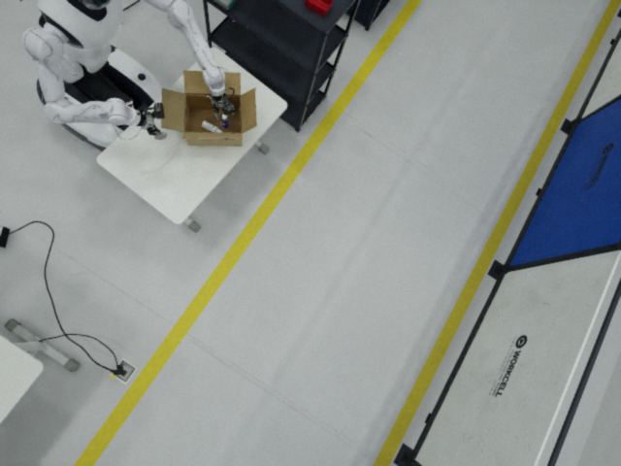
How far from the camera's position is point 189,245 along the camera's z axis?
2.761 m

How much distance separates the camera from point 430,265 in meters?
3.007

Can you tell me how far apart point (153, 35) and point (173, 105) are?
4.316ft

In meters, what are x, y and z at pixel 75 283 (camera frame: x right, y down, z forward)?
(-1.520, 0.329, 2.593)

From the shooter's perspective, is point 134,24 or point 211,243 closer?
point 211,243

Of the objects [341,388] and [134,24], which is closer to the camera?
[341,388]

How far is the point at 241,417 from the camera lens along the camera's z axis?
2574mm

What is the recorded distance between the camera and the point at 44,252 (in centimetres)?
260.5

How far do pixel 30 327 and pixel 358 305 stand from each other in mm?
2115

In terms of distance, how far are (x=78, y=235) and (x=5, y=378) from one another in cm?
104.7

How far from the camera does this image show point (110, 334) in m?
2.561

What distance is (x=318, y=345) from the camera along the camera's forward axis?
9.025 feet

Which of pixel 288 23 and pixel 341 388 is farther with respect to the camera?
pixel 341 388

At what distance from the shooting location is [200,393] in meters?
2.568

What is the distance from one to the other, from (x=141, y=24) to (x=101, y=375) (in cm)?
253.8

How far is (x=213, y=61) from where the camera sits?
78.94 inches

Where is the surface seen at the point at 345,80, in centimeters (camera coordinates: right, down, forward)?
(28.6, -123.4, 324.2)
